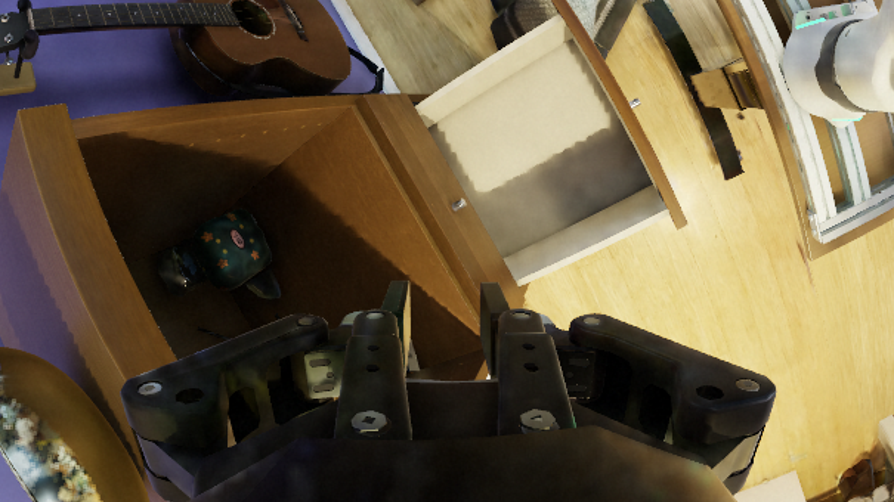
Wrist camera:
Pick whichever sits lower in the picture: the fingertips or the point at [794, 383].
the point at [794, 383]
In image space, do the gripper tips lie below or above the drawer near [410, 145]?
below
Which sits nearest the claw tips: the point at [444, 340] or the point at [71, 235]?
the point at [71, 235]
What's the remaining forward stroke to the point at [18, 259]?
42 mm
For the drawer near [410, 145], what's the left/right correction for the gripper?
43 mm to the left
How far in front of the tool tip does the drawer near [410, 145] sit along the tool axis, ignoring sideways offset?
404 mm
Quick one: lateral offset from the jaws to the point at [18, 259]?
294 mm to the left
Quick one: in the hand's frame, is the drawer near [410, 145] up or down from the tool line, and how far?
72 mm up
